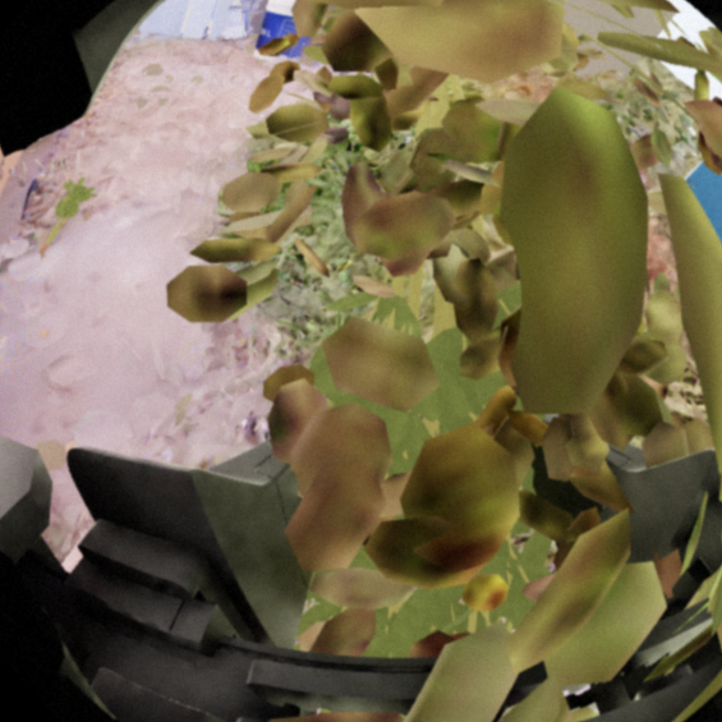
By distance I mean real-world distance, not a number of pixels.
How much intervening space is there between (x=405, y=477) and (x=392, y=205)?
5.3cm

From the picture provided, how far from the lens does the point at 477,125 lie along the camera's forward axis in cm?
6.6

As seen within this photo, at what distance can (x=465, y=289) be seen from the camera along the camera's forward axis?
7.9 centimetres

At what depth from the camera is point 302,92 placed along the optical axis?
3.049 feet

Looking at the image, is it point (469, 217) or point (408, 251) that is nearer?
point (408, 251)

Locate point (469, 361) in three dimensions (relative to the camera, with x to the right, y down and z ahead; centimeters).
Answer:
(2.5, 0.0, 7.9)

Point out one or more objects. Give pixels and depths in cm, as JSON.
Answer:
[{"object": "small green leafy plant", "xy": [73, 198], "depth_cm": 46.1}]

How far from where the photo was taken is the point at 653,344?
0.159ft

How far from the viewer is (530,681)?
0.84 inches

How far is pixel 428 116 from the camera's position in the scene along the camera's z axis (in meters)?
0.115

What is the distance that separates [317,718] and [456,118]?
0.109 metres

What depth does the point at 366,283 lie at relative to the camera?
95mm

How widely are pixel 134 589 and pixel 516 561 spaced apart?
9.8 centimetres

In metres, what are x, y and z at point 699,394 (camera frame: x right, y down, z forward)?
(0.463, 0.054, 0.325)

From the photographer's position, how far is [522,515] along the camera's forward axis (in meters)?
0.061

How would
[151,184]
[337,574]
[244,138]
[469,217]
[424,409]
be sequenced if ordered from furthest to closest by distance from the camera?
1. [244,138]
2. [151,184]
3. [424,409]
4. [469,217]
5. [337,574]

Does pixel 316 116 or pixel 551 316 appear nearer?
pixel 551 316

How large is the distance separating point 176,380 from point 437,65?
46.9 centimetres
